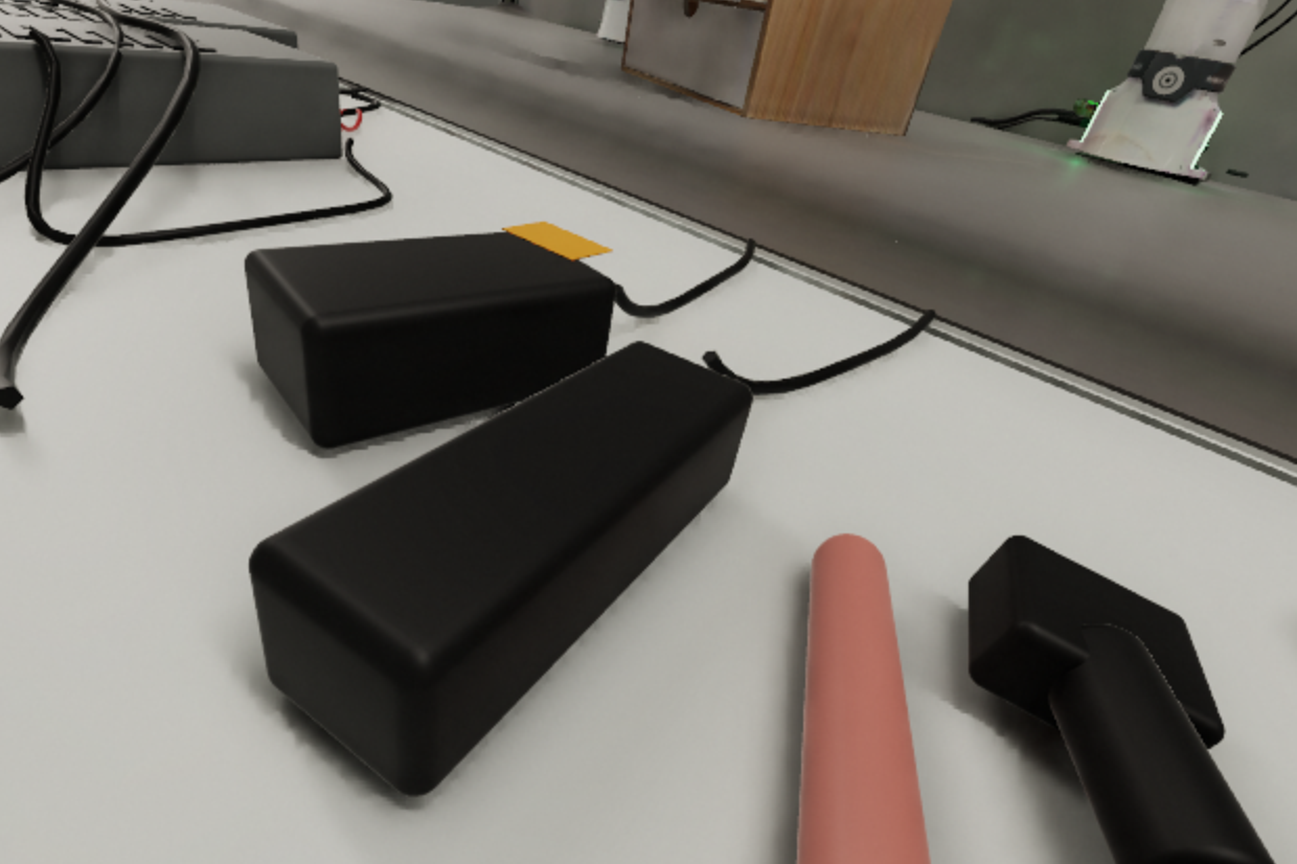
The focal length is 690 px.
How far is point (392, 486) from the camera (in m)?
0.108
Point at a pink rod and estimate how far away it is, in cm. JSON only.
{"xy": [856, 706], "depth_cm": 10.5}
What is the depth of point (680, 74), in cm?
90.6
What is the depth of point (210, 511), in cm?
13.9
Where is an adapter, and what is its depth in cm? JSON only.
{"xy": [431, 607], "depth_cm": 8.9}
